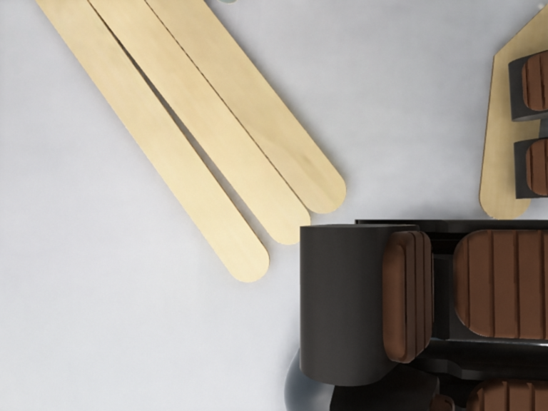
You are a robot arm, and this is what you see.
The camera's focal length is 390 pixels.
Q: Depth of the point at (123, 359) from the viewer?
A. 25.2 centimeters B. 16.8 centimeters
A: B
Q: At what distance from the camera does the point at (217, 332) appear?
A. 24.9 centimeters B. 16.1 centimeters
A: B
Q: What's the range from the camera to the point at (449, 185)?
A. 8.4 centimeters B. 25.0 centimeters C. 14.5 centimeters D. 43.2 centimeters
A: C
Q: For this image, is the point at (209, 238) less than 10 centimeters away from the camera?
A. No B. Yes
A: A
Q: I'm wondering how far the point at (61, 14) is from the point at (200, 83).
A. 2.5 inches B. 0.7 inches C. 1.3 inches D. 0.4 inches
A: A
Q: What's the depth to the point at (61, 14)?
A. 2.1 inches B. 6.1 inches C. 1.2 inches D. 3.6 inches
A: B
